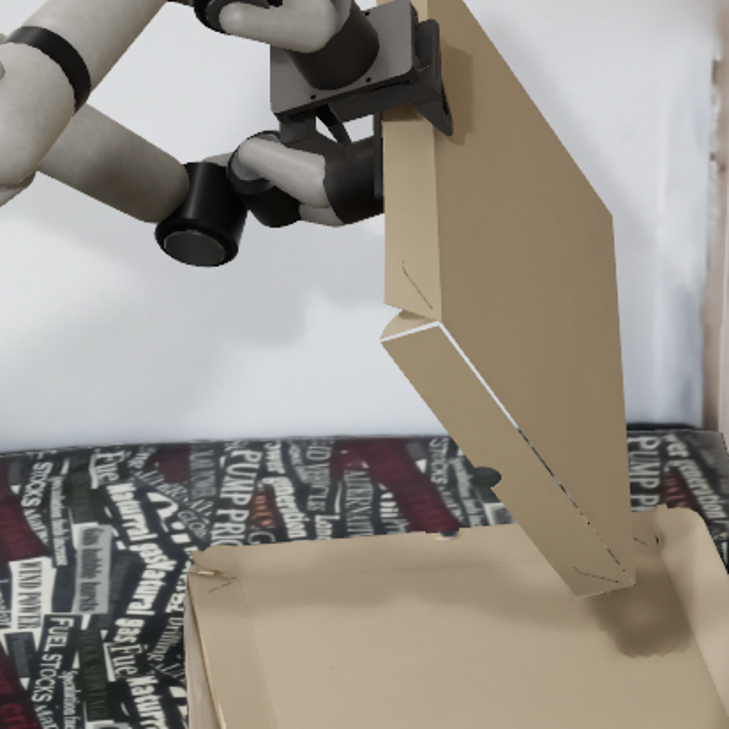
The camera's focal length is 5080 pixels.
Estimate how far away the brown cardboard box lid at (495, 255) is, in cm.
372.2
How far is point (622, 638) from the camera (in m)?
3.852
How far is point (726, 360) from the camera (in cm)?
424.7
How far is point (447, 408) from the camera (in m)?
3.389
